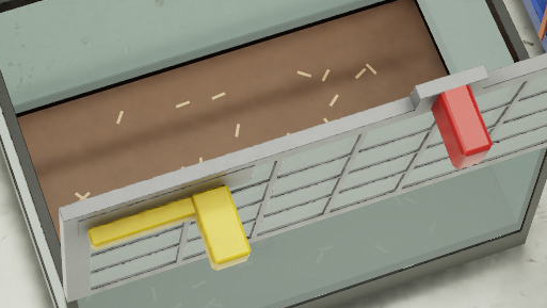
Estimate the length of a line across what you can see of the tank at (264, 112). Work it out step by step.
Actual size ≈ 23.2 cm
Endpoints: (17, 195), (515, 29)
Apparent size = sqrt((515 - 17)^2 + (195 - 29)^2) = 525 px
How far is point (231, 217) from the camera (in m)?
0.711
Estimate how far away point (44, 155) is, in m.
0.980
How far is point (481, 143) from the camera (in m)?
0.697
